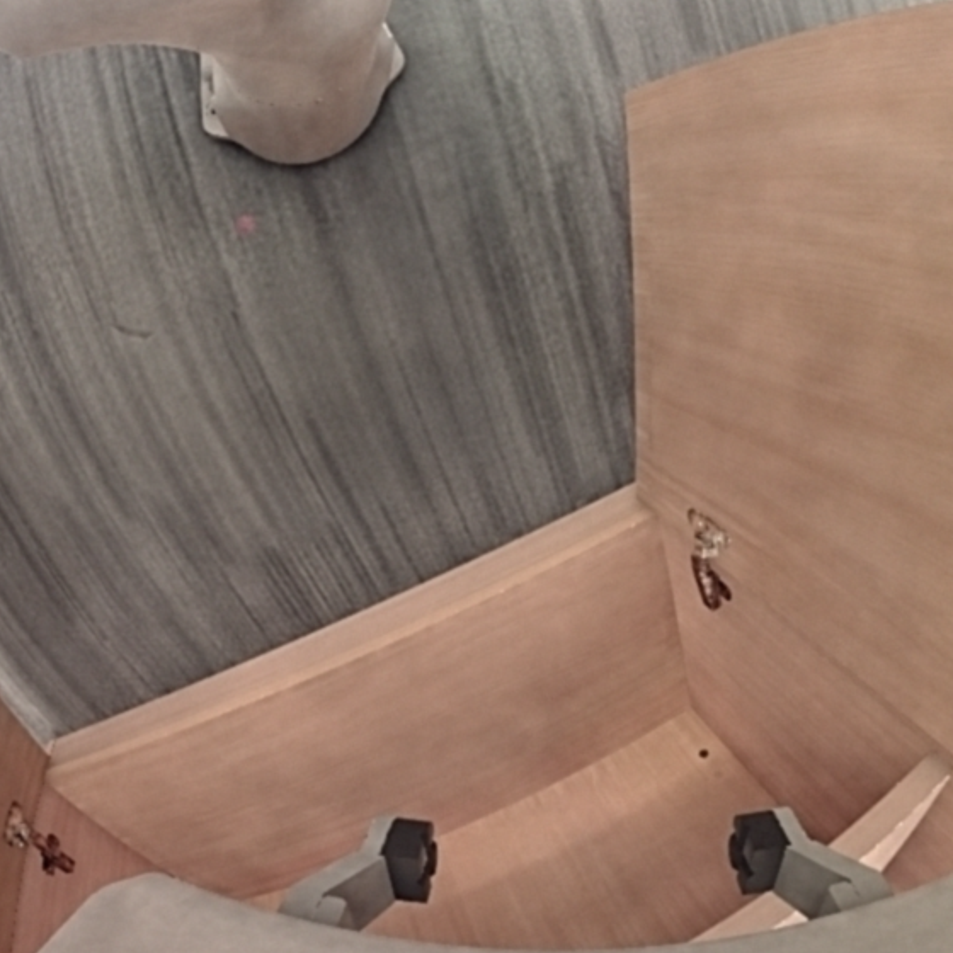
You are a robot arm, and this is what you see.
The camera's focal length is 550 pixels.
Sideways distance, fingertips to point (237,38)? Answer in cm. Positive means right. -> -13.9
Where is point (909,26) left-right relative to the gripper fingers, and how far? Answer in cm. Count right as positive. -> +18.6
Estimate depth: point (909,26). Answer in cm. -> 18.7
In the image seen by the wrist camera, must the arm shift upward or downward to aim at point (909,26)? -> up
Along the viewing direction, how far away is point (237,38)? Answer in cm. -> 15.0
